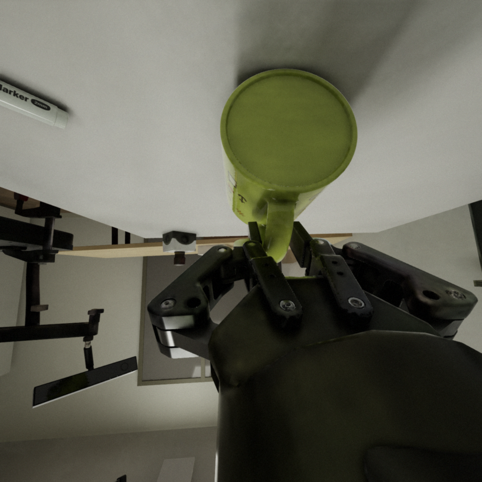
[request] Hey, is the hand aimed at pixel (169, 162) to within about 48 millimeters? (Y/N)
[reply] N.
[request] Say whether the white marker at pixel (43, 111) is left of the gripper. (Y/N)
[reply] Y.
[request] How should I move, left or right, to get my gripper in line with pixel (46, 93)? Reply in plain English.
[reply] The side of the gripper that pixel (46, 93) is on is the left.
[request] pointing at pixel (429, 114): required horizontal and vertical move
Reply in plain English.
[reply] Relative to where the gripper currently aims, pixel (429, 114) lies 134 millimeters right and 88 millimeters up.
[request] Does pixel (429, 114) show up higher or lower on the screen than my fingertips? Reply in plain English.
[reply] Pixel (429, 114) is higher in the photo.
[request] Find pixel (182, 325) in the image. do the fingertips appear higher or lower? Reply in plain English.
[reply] The fingertips are higher in the image.
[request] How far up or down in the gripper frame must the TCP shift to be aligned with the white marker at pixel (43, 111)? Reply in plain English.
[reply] The vertical component of the white marker at pixel (43, 111)'s offset from the gripper axis, in the wrist image, is 88 millimeters up.
